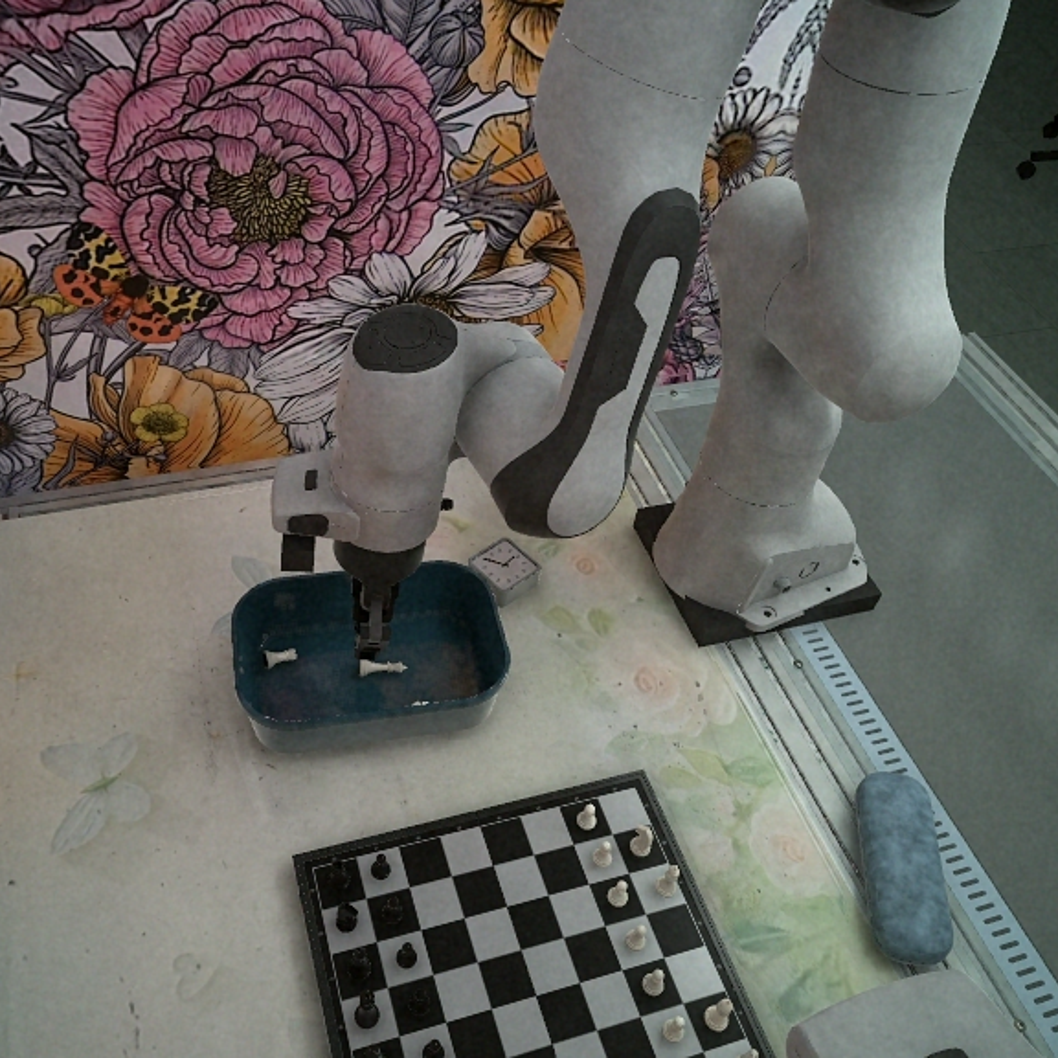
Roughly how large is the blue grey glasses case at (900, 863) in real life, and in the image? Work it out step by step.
Actual size ≈ 16.1 cm
Edges: (885, 771), (917, 965)
Apparent size = sqrt((917 - 885)^2 + (965 - 771)^2) = 197 px
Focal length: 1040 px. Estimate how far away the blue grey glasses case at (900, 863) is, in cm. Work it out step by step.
Distance = focal length * actual size / apparent size = 1040 * 16.1 / 197 = 85.0 cm
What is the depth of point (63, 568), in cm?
104.4
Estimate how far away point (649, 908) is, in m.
0.83
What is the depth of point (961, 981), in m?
0.33
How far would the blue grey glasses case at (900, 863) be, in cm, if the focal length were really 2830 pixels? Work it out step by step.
Distance = focal length * actual size / apparent size = 2830 * 16.1 / 197 = 231.3 cm
